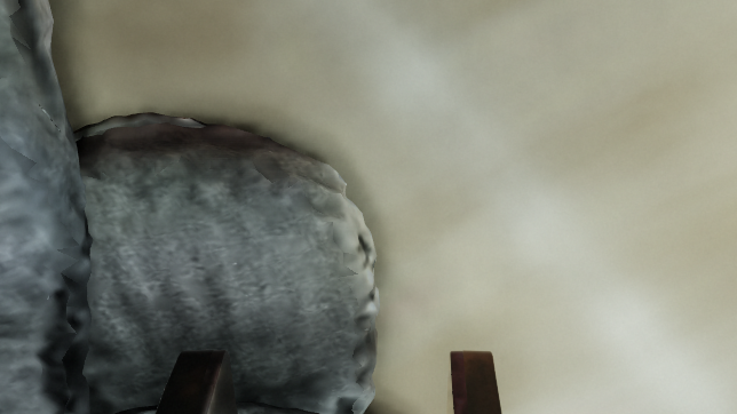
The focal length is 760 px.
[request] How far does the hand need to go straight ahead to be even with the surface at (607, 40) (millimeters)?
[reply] 21 mm
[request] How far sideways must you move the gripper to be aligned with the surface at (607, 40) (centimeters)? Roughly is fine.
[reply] right 4 cm
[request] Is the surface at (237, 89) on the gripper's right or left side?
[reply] left
